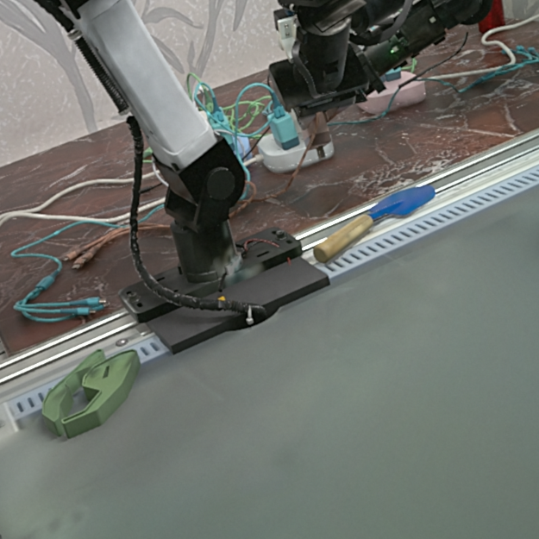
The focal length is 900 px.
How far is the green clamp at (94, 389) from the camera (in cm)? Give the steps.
Physical span ~ 11.3 cm
Endpoints: (49, 431), (137, 352)
Span in the image = sqrt((137 - 49)**2 + (431 - 352)**2) = 118 px
Depth = focal length * physical span / span in the image = 900 * 11.3 / 118 = 86.2 cm
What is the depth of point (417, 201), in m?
1.061
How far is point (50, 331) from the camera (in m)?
1.004
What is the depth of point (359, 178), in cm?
118.6
